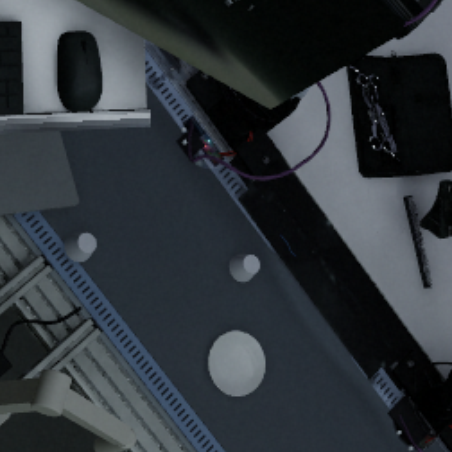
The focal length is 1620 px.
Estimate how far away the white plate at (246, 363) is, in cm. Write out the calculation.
True size ≈ 10.9 cm
Opposite edges: (236, 330), (236, 396)
Size in the image = 396 - 330 = 66 px
Distance from the camera = focal length * true size / size in the image = 1620 * 10.9 / 66 = 267.5 cm
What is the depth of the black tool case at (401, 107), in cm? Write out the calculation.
True size ≈ 22.7 cm
Opposite edges: (395, 54), (409, 175)
Size in the image = sqrt((409 - 395)^2 + (175 - 54)^2) = 122 px
Distance from the camera = focal length * true size / size in the image = 1620 * 22.7 / 122 = 301.4 cm
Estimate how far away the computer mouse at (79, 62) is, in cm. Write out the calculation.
True size ≈ 10.7 cm
Opposite edges: (79, 30), (79, 110)
Size in the image = 110 - 30 = 80 px
Distance from the camera = focal length * true size / size in the image = 1620 * 10.7 / 80 = 216.7 cm
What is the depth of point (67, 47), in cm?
216.7
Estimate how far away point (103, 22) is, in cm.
221.6
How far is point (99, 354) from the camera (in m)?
2.543
